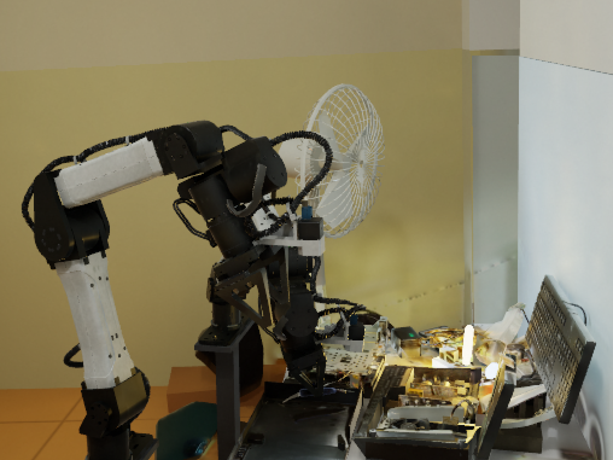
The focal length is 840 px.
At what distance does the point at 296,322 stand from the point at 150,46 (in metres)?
1.932

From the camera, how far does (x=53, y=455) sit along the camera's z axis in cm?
277.7

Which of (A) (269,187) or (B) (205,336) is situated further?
(B) (205,336)

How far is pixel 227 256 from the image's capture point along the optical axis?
43.34 inches

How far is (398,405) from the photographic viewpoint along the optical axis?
1473mm

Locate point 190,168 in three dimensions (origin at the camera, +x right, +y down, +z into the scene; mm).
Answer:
(-148, -79, 1071)

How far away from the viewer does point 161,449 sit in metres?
2.695

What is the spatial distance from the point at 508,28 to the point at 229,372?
148.5 centimetres

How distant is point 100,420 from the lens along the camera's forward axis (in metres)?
1.227

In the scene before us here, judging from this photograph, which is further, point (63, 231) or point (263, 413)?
point (263, 413)

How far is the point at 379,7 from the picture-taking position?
2.897 meters

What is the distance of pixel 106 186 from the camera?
1151mm

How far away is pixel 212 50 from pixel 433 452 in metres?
2.027

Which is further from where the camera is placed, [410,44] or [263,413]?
[410,44]

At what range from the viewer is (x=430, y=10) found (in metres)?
2.885

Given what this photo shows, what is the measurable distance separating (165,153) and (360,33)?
6.435 feet

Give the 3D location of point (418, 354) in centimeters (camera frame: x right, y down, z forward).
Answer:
(23.4, 26.1, 175.0)

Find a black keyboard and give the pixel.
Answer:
(558, 322)
